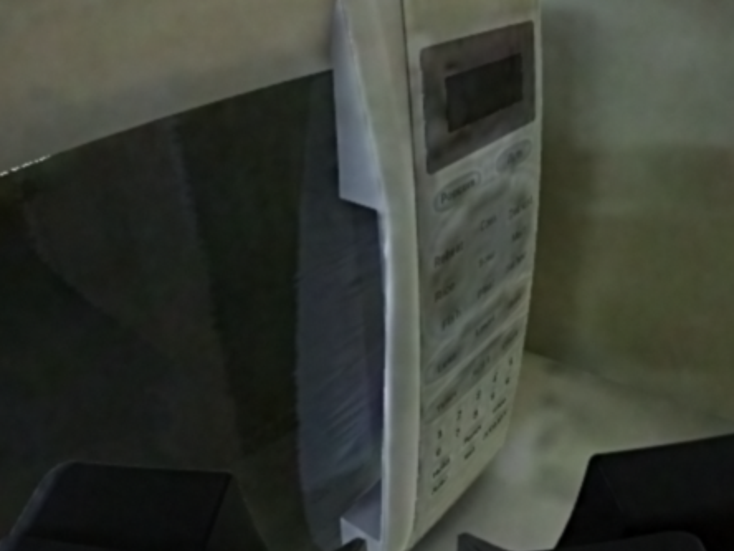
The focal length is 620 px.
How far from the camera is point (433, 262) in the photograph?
0.21m

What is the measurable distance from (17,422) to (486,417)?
237mm

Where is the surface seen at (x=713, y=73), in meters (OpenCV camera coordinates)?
(0.194, -0.111, 0.294)

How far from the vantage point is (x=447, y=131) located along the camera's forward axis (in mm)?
196

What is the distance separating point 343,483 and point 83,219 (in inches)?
5.85

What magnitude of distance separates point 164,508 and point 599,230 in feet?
1.26

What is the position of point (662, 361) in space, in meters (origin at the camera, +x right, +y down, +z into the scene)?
(0.208, 0.064, 0.399)

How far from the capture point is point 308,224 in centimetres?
17.0

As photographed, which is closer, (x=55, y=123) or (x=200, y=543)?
(x=200, y=543)

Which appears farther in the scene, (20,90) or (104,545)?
(20,90)

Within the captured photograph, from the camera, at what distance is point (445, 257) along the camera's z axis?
0.22 metres

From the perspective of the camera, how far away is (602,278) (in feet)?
1.32

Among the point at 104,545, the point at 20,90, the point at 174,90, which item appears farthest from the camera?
the point at 174,90

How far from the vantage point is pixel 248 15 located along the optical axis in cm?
13.4

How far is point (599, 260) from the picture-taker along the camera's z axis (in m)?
0.40

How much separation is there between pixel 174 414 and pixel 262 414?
0.107ft

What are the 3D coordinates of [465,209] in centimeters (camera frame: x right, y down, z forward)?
(3.5, -2.4, 21.9)

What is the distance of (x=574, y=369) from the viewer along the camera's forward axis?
0.45 metres

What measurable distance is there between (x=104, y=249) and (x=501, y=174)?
0.516 feet

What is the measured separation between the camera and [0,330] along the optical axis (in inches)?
4.28

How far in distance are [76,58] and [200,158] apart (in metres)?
0.04

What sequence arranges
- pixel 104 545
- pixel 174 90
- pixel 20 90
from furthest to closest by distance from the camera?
pixel 174 90, pixel 20 90, pixel 104 545
